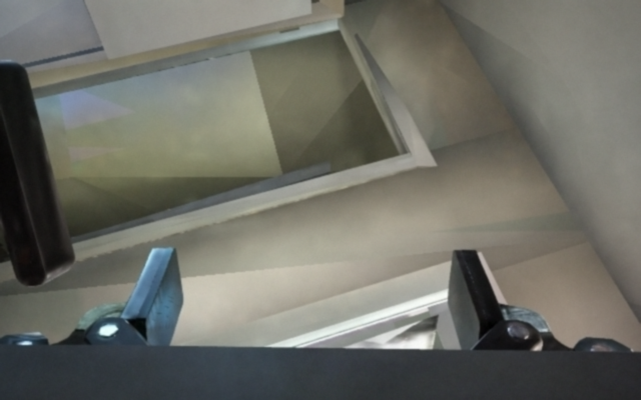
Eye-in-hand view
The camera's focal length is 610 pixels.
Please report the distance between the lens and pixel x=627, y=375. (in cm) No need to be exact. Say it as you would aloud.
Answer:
Two centimetres.
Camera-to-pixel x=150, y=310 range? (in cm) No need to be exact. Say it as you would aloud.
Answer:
Sixteen centimetres.
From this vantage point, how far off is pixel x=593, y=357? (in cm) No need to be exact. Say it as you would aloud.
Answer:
Two centimetres.
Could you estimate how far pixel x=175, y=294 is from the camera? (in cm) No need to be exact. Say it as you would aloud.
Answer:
Nineteen centimetres.
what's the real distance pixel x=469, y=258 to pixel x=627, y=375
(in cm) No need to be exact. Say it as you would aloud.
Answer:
Seventeen centimetres.
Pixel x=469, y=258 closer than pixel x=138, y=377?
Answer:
No.
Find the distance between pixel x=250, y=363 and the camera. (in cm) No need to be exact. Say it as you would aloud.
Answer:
Two centimetres.
